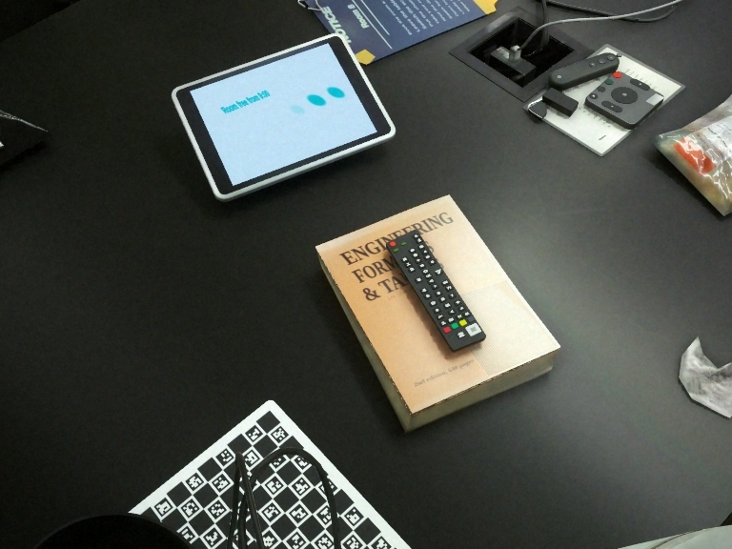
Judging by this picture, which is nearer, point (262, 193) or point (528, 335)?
point (528, 335)

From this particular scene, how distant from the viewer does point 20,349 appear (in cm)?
90.6

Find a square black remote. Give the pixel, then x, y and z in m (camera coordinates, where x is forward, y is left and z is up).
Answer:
[627,106], at (1.095, -0.365, 0.235)

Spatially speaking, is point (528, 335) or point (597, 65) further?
point (597, 65)

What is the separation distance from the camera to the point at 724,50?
46.30 inches

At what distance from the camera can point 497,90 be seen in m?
1.14

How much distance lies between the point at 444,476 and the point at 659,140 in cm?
54.7

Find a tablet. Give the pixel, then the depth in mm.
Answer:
(251,117), 1044 mm

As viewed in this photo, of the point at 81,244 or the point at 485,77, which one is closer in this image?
the point at 81,244

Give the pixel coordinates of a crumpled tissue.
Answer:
[723,400]

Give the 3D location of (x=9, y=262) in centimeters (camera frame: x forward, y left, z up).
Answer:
(98.1, 46.5, 1.5)

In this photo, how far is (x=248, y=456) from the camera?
0.82 meters

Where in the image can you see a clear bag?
[711, 151]

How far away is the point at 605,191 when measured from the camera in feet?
3.37

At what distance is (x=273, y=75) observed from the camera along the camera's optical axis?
1072mm

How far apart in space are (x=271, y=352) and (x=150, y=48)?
1.990 feet

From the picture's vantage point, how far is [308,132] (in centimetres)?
104.0

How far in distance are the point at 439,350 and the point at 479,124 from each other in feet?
1.31

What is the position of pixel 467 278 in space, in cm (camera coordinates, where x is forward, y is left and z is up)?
(90.2, -11.8, -0.5)

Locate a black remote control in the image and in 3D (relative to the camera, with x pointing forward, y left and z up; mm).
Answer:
(430, 279), at (882, -73, -6)

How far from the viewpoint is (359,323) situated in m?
0.87

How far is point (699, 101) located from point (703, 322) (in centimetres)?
37.5
